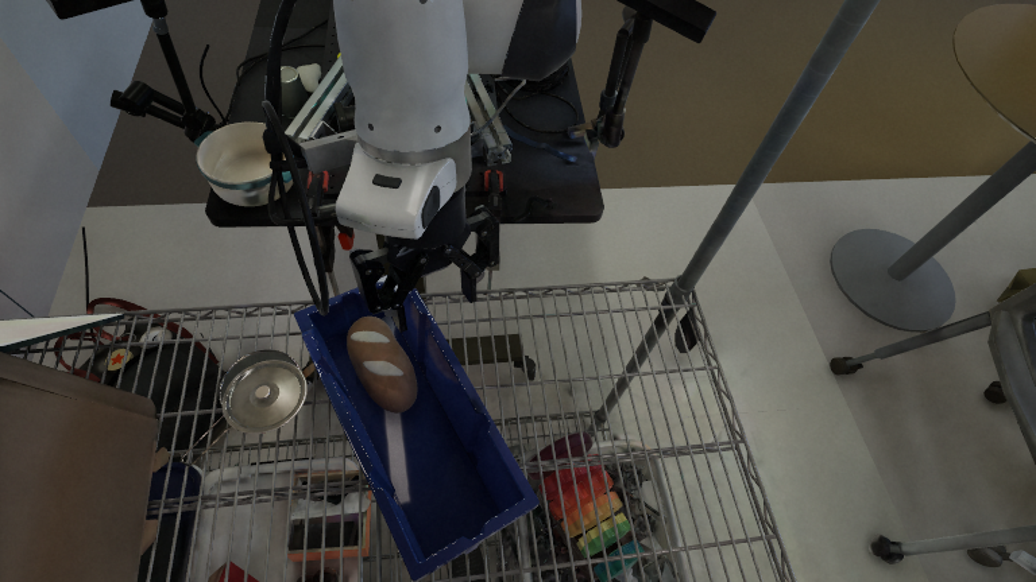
What's the end-to-end length of the toy bread? Measure in cm.
about 13.4 cm
Before I do anything, I need to know how wide the toy bread is. Measure in cm.
about 6.5 cm
Give me the range from the camera to the silver lid at 247,400. Measure in cm.
about 68.5 cm
